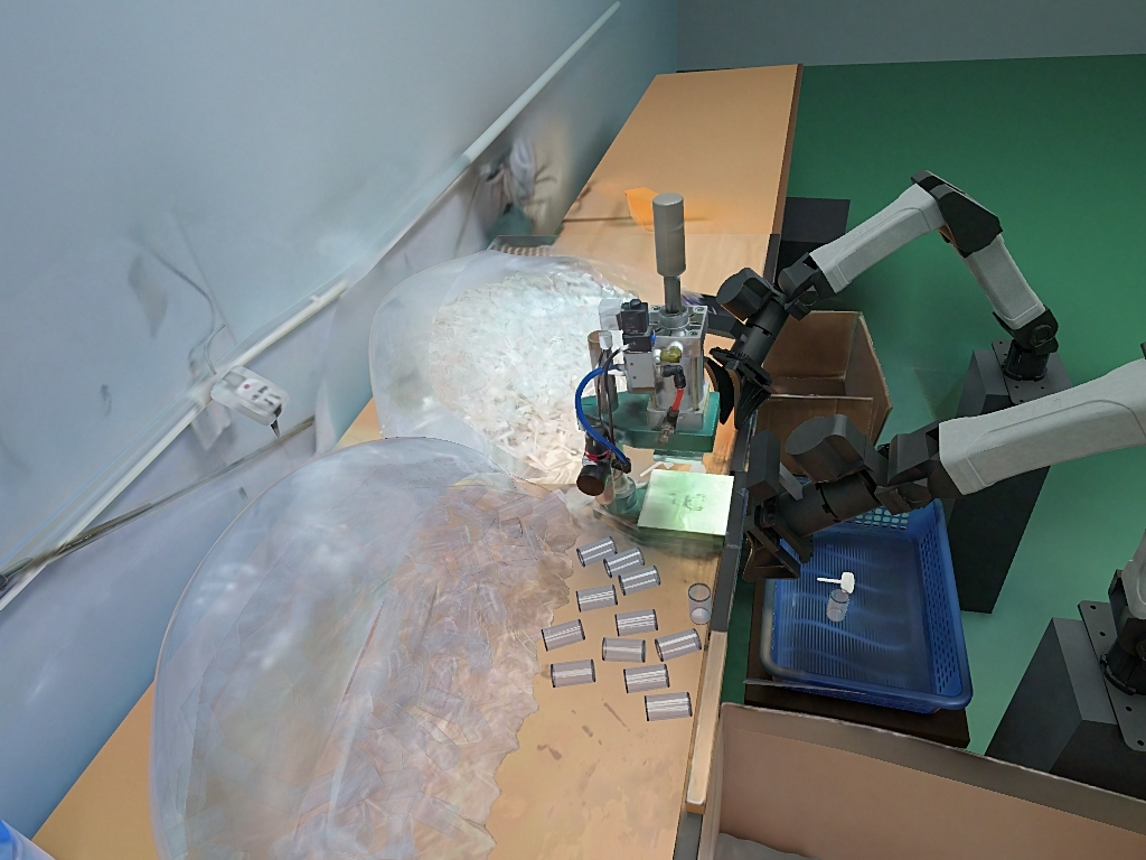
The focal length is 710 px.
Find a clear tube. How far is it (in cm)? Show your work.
Location: (685, 644)
Edges: (656, 651), (699, 638)
Span in the image = √((699 - 656)² + (651 - 638)²) = 45 px
True span ≈ 6.2 cm
Depth = focal length × true span / span in the image = 710 × 6.2 / 45 = 97.8 cm
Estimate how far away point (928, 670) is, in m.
1.091
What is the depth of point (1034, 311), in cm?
116.1
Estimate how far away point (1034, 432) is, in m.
0.659
